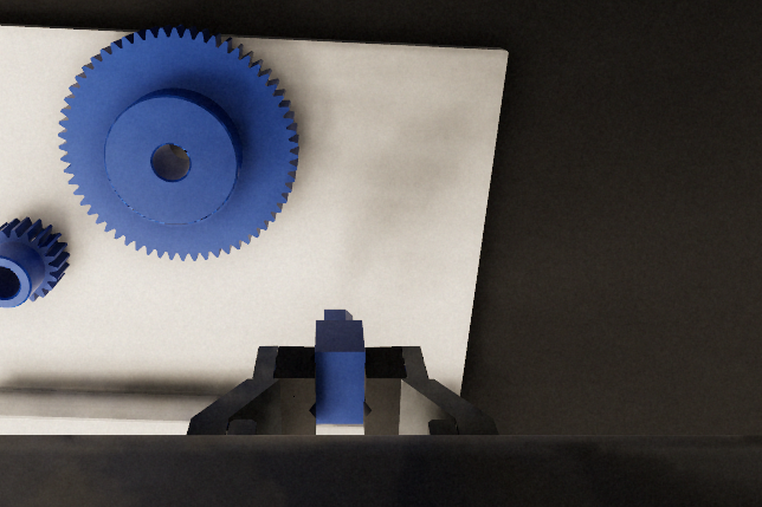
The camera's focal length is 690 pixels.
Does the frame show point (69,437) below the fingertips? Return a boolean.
true
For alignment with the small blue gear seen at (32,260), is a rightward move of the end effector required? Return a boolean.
false
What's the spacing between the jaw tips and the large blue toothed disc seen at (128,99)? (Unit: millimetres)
around 87 mm
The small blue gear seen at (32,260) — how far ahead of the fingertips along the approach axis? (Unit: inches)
around 0.7 in
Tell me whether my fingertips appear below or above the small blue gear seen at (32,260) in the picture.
below
